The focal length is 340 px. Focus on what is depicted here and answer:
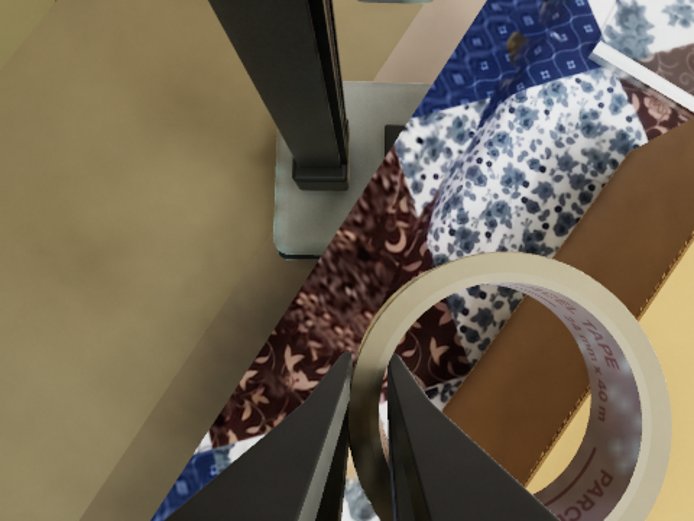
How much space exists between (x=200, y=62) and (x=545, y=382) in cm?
132.6

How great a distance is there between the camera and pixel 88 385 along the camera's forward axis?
1069 mm

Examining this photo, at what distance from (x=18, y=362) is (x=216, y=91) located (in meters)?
0.997

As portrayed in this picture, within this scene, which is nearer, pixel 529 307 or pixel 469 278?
pixel 469 278

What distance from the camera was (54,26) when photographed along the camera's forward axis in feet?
3.886

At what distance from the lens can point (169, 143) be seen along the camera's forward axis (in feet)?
3.685

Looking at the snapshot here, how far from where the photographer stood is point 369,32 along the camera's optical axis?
3.664 ft

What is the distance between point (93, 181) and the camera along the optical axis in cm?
112.7

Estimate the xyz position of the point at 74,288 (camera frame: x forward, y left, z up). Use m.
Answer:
(1.099, 0.802, -0.085)

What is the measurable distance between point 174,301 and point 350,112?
758mm

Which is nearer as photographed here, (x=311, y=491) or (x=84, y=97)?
(x=311, y=491)

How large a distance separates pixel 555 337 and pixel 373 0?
1.007 feet

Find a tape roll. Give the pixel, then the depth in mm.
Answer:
(619, 462), 94 mm

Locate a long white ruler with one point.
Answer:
(681, 104)

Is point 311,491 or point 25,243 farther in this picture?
point 25,243

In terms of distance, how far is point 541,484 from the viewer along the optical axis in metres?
0.138

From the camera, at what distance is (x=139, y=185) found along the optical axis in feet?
3.663

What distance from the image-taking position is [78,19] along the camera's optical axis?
1182 mm

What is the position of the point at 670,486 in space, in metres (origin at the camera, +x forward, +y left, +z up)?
(0.134, -0.143, -0.100)
